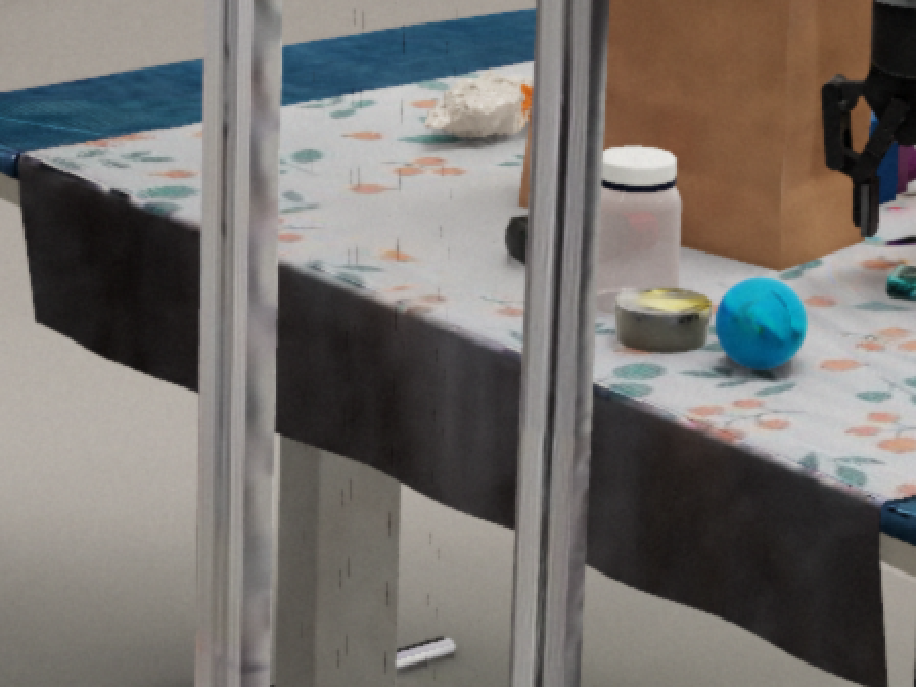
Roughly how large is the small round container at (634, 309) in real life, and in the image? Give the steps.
Actual span ≈ 6.1 cm
Edges: (615, 319), (711, 319)
Span in the image = 711 − 615 = 96 px
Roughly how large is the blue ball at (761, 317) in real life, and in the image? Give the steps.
Actual span ≈ 5.9 cm
Edges: (761, 276), (761, 369)
Span in the image = 369 − 276 = 93 px
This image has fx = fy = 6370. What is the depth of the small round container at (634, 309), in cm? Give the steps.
Depth = focal length × actual span / span in the image = 6370 × 6.1 / 96 = 404.8 cm
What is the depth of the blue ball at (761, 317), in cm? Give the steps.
Depth = focal length × actual span / span in the image = 6370 × 5.9 / 93 = 404.1 cm
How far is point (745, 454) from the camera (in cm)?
390.1
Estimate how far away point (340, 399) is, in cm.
422.3
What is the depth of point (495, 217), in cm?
434.9
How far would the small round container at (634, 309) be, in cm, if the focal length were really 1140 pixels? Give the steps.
Depth = focal length × actual span / span in the image = 1140 × 6.1 / 96 = 72.4 cm
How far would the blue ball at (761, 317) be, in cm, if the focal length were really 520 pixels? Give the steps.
Depth = focal length × actual span / span in the image = 520 × 5.9 / 93 = 33.0 cm
